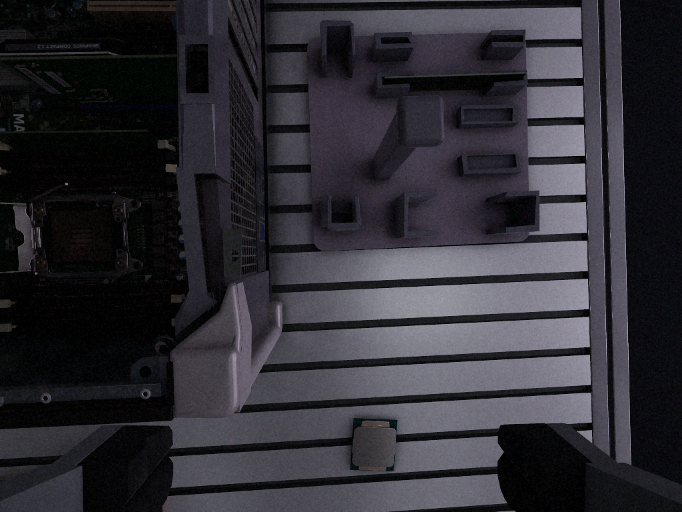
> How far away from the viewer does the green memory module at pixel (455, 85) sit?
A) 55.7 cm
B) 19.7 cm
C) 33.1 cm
C
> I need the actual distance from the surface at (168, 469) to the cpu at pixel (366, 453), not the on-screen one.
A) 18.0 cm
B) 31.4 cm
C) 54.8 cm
B
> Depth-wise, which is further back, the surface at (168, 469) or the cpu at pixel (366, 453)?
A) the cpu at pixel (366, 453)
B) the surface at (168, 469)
A
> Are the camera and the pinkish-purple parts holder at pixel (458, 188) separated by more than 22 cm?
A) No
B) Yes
B
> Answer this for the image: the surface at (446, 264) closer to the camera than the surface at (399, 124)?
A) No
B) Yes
A
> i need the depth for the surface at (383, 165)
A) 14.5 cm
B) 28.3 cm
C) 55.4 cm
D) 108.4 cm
B
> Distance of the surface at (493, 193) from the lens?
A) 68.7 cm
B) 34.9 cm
B
